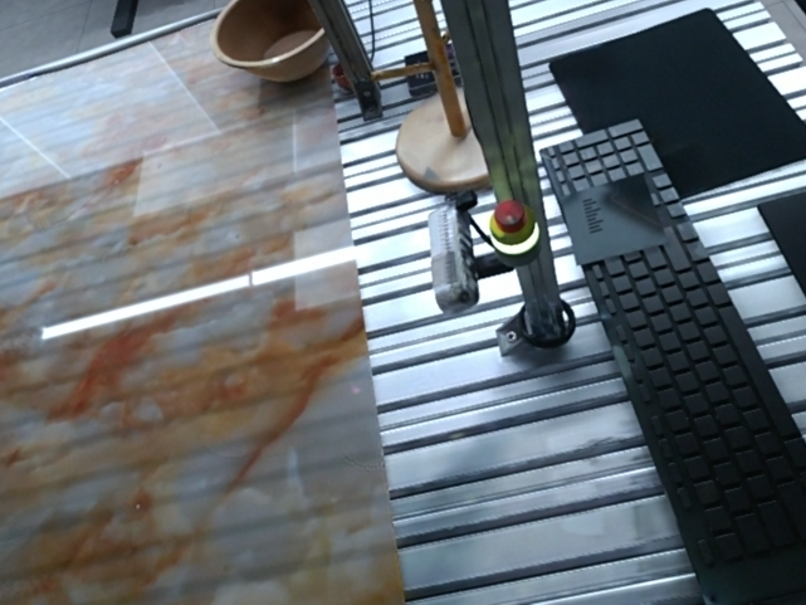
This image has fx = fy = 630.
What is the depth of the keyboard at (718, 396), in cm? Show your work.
Physical size: about 44.7 cm
Endpoints: (617, 124), (792, 595)
Apparent size = sqrt((792 - 617)^2 + (595 - 124)^2) = 502 px
Depth = focal length * physical size / apparent size = 630 * 44.7 / 502 = 56.1 cm
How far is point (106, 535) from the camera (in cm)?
59.9
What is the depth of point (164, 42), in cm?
103.3
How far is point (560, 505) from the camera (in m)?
0.521
